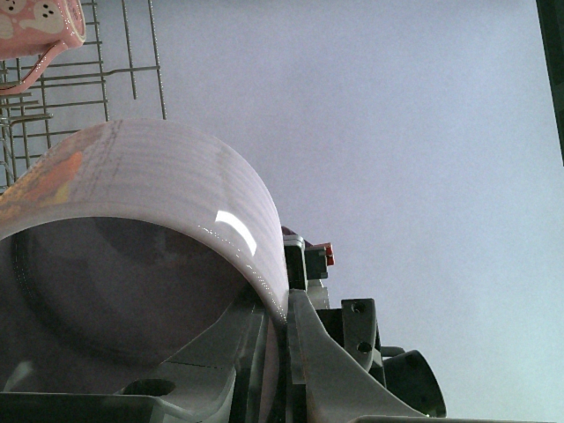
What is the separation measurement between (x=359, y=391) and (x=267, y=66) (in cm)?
80.4

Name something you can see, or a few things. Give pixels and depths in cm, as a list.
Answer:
- grey wire dish rack [4,144]: 60.5 cm

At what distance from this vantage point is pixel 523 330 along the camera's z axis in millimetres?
861

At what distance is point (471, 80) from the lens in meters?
0.89

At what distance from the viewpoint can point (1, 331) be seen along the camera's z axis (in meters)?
0.16

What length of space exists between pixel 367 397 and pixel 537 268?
91.0 cm

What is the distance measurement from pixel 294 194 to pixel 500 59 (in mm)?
454

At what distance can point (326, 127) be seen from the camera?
841mm

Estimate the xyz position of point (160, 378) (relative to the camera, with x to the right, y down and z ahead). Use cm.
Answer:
(-1.9, 2.6, 7.7)

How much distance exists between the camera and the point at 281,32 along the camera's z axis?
2.775ft

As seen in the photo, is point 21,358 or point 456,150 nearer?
point 21,358

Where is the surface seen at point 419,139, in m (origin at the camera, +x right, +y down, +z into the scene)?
(0.238, -0.124, 0.865)

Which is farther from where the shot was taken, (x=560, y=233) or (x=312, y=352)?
(x=560, y=233)

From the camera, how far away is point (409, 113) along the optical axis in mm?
867

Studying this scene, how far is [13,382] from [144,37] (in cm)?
74.7

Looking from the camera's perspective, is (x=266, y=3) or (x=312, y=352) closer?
(x=312, y=352)

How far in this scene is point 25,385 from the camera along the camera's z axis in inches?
6.31

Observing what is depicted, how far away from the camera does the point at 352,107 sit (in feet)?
2.79
